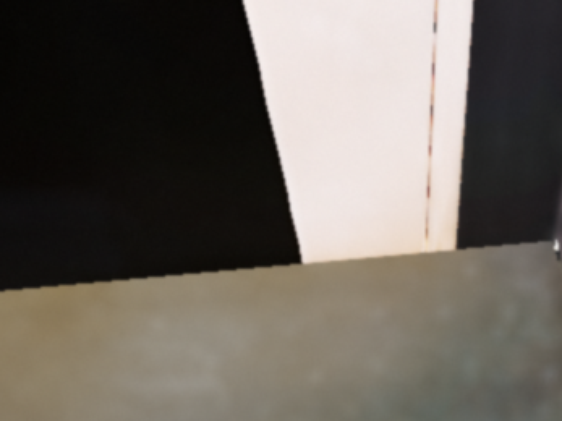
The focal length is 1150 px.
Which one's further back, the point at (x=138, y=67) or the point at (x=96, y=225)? The point at (x=96, y=225)
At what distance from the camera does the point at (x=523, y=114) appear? 638 mm
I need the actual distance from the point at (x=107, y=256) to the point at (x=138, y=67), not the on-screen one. 162 mm
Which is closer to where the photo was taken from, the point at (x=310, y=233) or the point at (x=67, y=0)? The point at (x=67, y=0)
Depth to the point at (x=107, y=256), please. 717 mm
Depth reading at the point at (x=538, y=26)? 587 mm
